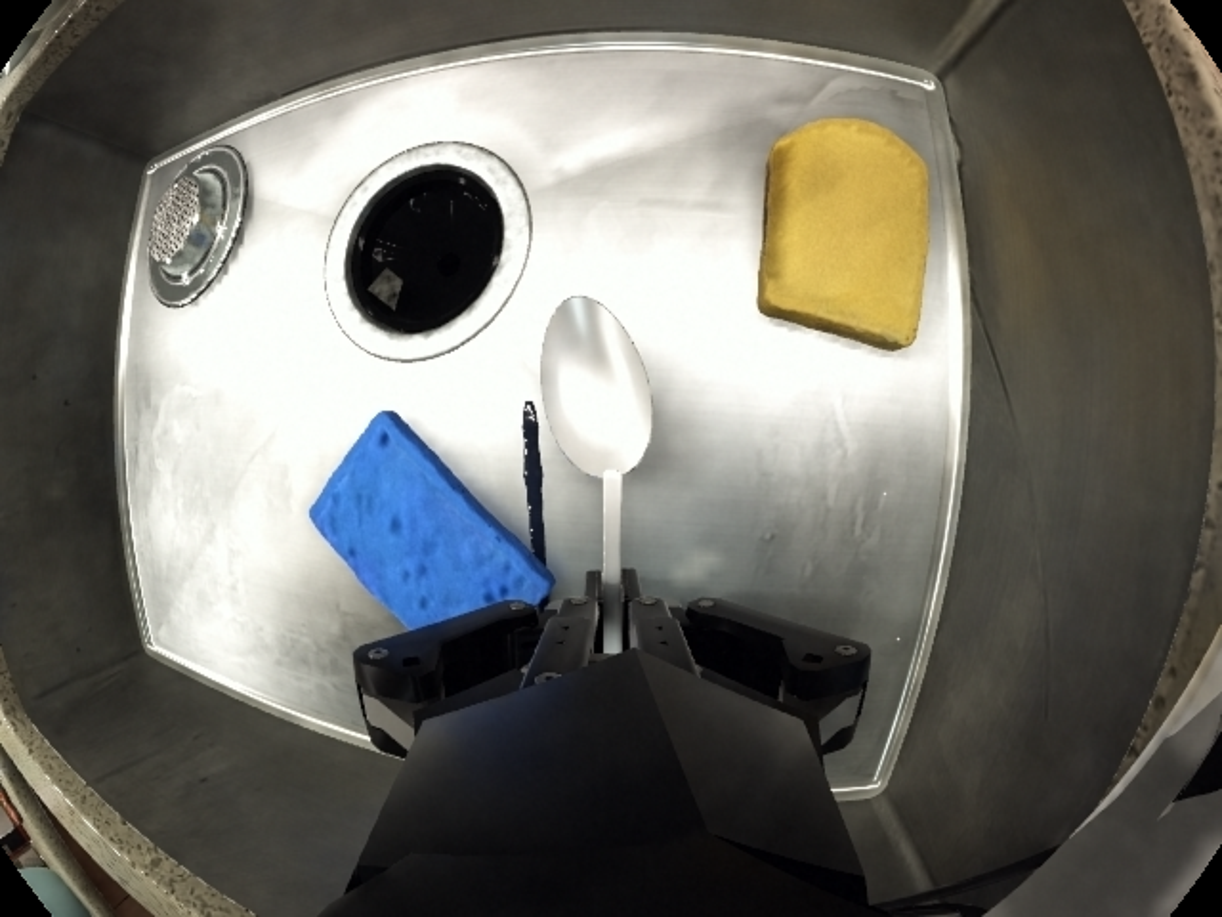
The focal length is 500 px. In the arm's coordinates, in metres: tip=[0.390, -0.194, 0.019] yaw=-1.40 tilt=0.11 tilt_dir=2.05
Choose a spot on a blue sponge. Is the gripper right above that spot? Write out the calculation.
Blue sponge: at (377, 493)
Going straight down, the gripper lands at: (617, 574)
Offset right in the picture ≈ -0.109 m
Offset up in the picture ≈ 0.036 m
Picture right, in the arm's axes = (cos(yaw), sin(yaw)) = (cos(-1.40), sin(-1.40)) = (0.170, -0.985)
Picture up, in the arm's axes = (-sin(yaw), cos(yaw)) = (0.985, 0.170)
Move = offset right × picture right + offset up × picture up = -0.109 × (0.170, -0.985) + 0.036 × (0.985, 0.170) = (0.017, 0.113) m
Goal = tip + move = (0.390, -0.194) + (0.017, 0.113) = (0.407, -0.081) m
Distance to move = √(0.017² + 0.113²) = 0.114 m
Lined up (within 0.02 m)? 0.114 ≥ 0.02, so no
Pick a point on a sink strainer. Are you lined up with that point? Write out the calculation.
Sink strainer: at (197, 203)
Going straight down, the gripper lands at: (617, 574)
Offset right in the picture ≈ -0.252 m
Offset up in the picture ≈ 0.207 m
Picture right, in the arm's axes = (cos(yaw), sin(yaw)) = (cos(-1.40), sin(-1.40)) = (0.170, -0.985)
Picture up, in the arm's axes = (-sin(yaw), cos(yaw)) = (0.985, 0.170)
Move = offset right × picture right + offset up × picture up = -0.252 × (0.170, -0.985) + 0.207 × (0.985, 0.170) = (0.161, 0.283) m
Goal = tip + move = (0.390, -0.194) + (0.161, 0.283) = (0.551, 0.089) m
Distance to move = √(0.161² + 0.283²) = 0.326 m
Lined up (within 0.02 m)? 0.326 ≥ 0.02, so no
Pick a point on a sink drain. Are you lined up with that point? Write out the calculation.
Sink drain: at (424, 230)
Going straight down, the gripper lands at: (617, 574)
Offset right in the picture ≈ -0.109 m
Offset up in the picture ≈ 0.174 m
Picture right, in the arm's axes = (cos(yaw), sin(yaw)) = (cos(-1.40), sin(-1.40)) = (0.170, -0.985)
Picture up, in the arm's axes = (-sin(yaw), cos(yaw)) = (0.985, 0.170)
Move = offset right × picture right + offset up × picture up = -0.109 × (0.170, -0.985) + 0.174 × (0.985, 0.170) = (0.153, 0.137) m
Goal = tip + move = (0.390, -0.194) + (0.153, 0.137) = (0.543, -0.057) m
Distance to move = √(0.153² + 0.137²) = 0.205 m
Lined up (within 0.02 m)? 0.205 ≥ 0.02, so no
